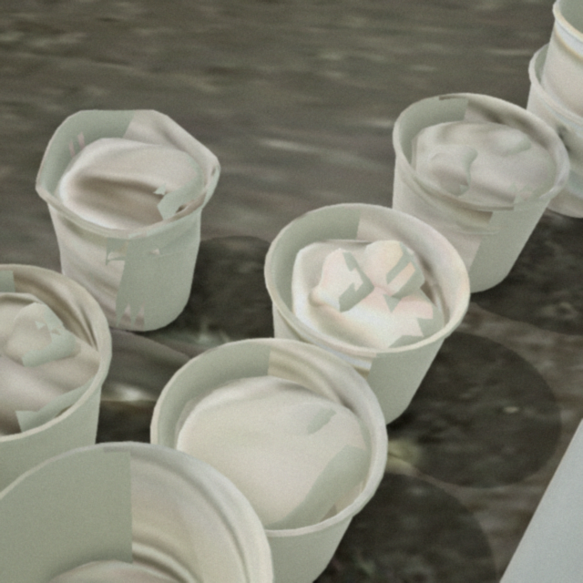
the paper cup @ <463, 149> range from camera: 33 cm
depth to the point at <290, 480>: 24 cm
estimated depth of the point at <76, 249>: 30 cm
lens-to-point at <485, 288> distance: 35 cm
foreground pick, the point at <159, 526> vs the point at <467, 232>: the point at <159, 526>
